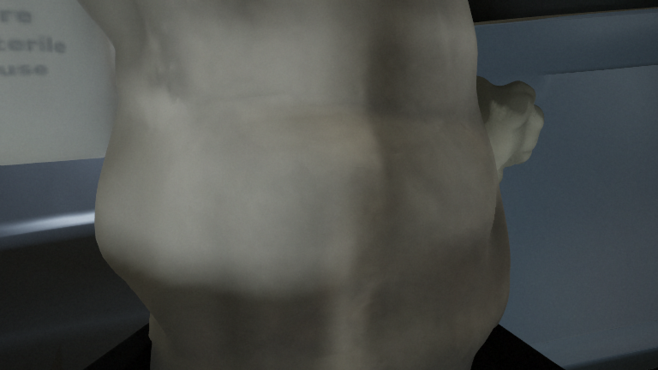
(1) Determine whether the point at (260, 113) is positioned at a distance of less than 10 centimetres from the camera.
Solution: Yes.
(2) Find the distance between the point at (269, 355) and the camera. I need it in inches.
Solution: Roughly 3 inches.
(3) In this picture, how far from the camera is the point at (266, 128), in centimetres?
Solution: 6 centimetres.
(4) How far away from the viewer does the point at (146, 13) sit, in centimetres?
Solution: It's 6 centimetres away.
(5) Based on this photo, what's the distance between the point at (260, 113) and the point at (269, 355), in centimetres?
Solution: Roughly 4 centimetres.
